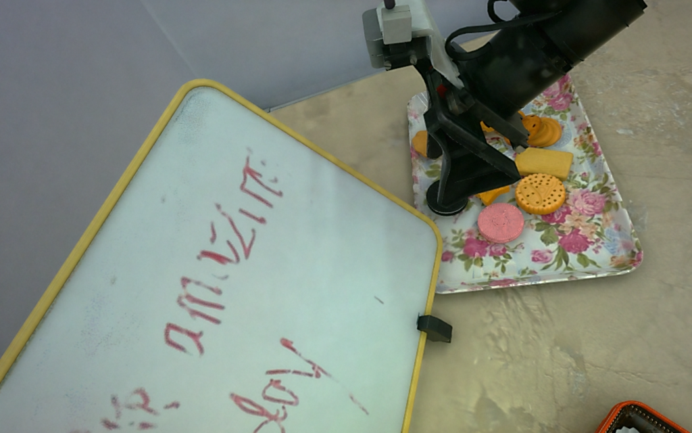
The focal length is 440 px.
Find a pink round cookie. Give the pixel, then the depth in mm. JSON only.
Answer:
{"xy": [509, 222], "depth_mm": 449}

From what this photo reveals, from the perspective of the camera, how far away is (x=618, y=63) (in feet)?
1.77

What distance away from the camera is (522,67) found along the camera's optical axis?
0.31 meters

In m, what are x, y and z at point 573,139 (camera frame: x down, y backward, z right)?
(-0.086, -0.492, 0.255)

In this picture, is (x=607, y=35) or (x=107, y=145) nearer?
(x=607, y=35)

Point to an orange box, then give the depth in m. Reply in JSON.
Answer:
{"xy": [605, 424], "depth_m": 0.290}

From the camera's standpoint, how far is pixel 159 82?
59.9 centimetres

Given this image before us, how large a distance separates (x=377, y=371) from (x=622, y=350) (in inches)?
8.06

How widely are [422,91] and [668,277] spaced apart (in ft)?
1.22

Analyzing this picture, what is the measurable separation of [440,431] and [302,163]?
0.26m

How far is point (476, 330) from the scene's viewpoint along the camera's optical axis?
412 mm

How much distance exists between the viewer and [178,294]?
11.66 inches

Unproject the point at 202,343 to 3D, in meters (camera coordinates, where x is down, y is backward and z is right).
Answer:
(0.085, -0.295, -0.097)

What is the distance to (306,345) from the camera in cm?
33.5

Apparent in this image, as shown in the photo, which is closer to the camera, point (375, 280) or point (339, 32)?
point (375, 280)

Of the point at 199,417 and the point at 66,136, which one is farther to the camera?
the point at 66,136

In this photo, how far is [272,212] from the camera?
1.158 ft

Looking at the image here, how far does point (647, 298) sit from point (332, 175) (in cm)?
29.5

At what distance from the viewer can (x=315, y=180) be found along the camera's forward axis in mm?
385
